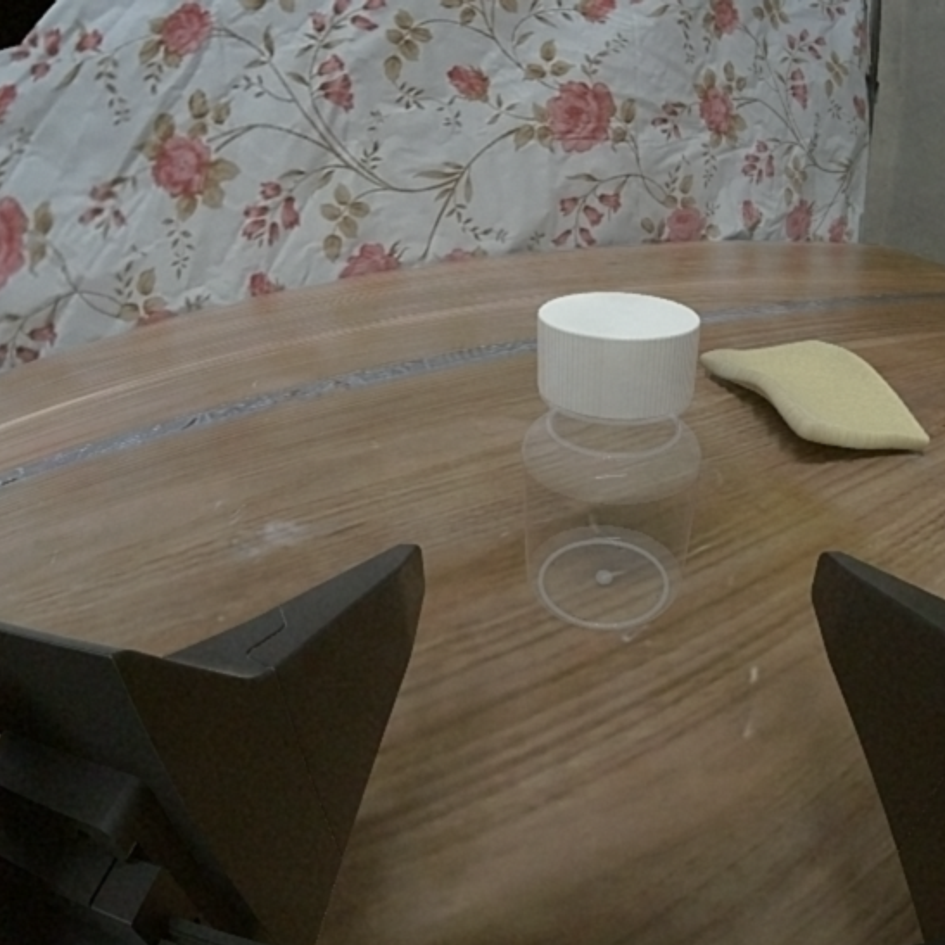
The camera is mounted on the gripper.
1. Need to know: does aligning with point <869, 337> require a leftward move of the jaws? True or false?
false
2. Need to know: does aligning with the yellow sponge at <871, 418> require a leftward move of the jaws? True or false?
false
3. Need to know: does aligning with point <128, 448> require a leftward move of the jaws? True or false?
true
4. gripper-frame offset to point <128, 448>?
231 mm to the left; 18 mm down; 136 mm forward
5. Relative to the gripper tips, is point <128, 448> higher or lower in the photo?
higher
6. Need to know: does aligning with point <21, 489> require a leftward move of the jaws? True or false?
true
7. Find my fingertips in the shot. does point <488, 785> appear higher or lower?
lower
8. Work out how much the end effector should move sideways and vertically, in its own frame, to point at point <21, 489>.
283 mm to the left; 25 mm down
